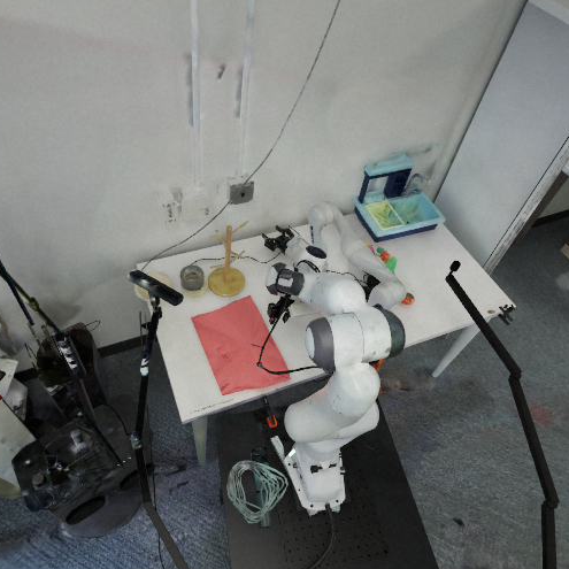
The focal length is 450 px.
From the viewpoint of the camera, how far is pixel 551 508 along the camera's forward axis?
42.86 inches

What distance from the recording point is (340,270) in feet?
6.985

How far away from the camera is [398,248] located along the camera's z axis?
2263mm

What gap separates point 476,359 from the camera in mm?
2810

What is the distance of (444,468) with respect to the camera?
2.382m

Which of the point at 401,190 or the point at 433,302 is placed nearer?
the point at 433,302

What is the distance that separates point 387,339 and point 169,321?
3.644 feet

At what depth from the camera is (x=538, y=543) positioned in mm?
2229

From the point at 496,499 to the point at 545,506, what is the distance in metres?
1.410

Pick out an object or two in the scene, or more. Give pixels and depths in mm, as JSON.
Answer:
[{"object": "wooden mug tree", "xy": [225, 284], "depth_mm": 1980}, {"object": "blue toy sink", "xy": [410, 212], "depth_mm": 2430}, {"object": "toy dish rack", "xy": [381, 207], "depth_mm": 2316}]

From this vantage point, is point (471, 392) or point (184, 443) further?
point (471, 392)

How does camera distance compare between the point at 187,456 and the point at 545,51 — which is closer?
the point at 545,51

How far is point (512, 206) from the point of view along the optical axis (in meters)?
2.086

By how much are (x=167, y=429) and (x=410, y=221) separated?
1645 mm

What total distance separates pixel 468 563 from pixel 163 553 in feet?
4.446

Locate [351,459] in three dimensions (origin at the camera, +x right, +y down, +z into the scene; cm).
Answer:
(21.8, 57.7, 154.2)

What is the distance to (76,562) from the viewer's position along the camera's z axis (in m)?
1.923

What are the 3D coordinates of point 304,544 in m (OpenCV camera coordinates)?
(0.055, 0.765, 1.376)
